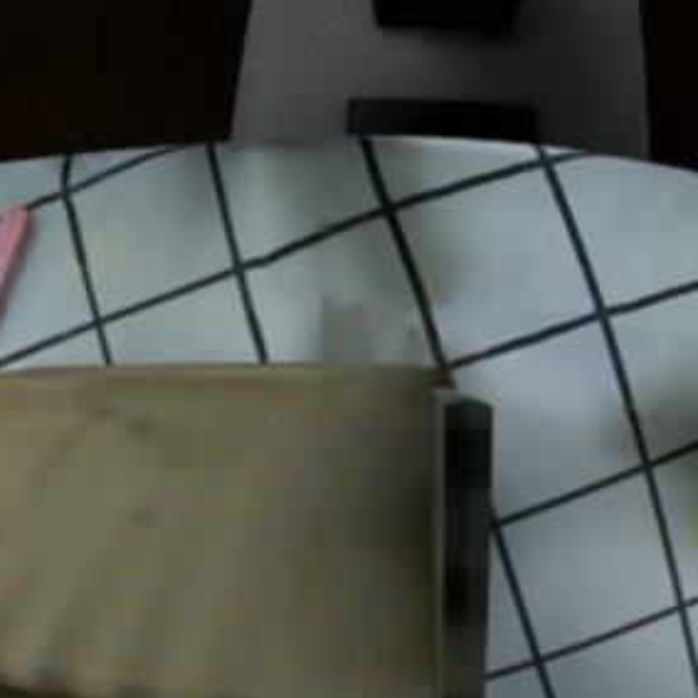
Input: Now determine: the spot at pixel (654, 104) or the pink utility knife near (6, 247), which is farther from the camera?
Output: The spot at pixel (654, 104)
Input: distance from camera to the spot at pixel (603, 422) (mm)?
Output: 260 mm
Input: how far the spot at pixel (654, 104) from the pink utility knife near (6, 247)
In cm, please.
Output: 84.9 cm
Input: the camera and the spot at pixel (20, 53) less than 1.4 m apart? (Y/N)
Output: Y
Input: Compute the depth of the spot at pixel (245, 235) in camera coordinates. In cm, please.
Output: 28.4 cm
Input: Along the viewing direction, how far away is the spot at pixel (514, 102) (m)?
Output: 0.612 m
